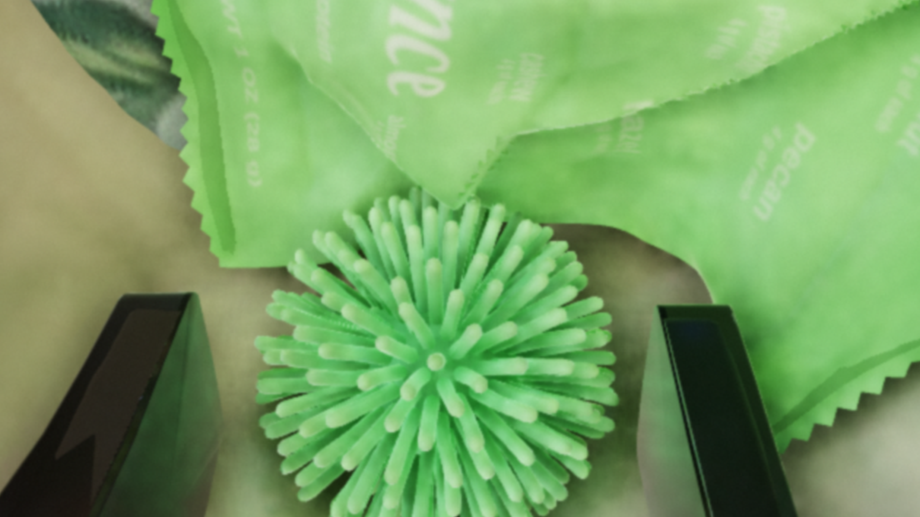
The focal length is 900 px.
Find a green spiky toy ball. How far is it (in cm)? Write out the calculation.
Position in the image: (378, 365)
Opposite edges: (277, 447), (588, 298)
Size in pixels = sqrt((588 - 277)**2 + (447 - 298)**2) = 345 px
Real size ~ 3.3 cm
Distance = focal length * real size / size in pixels = 900 * 3.3 / 345 = 8.6 cm
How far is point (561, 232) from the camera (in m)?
0.116
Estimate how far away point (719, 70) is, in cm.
8.2
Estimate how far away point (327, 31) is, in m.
0.079
